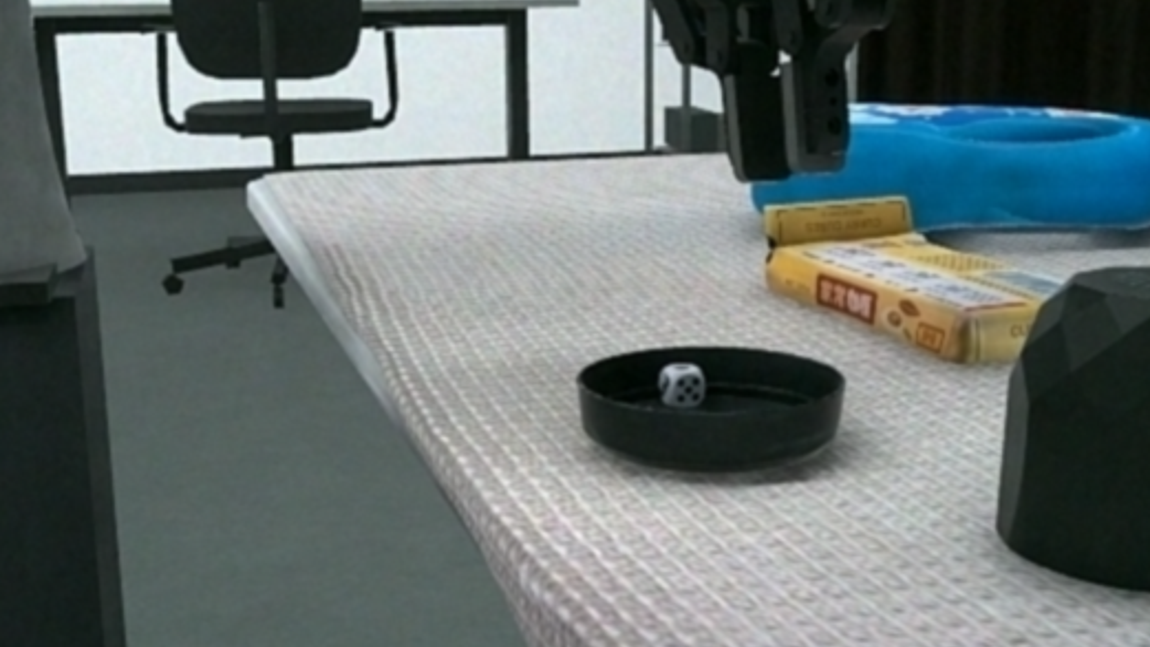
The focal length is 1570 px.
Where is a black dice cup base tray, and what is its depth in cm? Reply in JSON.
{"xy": [806, 407], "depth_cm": 44.5}
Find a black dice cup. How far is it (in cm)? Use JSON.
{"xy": [1146, 400], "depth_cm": 35.2}
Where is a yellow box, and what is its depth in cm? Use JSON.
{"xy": [857, 257], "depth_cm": 67.0}
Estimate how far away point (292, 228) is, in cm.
89.9
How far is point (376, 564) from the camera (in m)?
2.241
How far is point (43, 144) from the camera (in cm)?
75.1
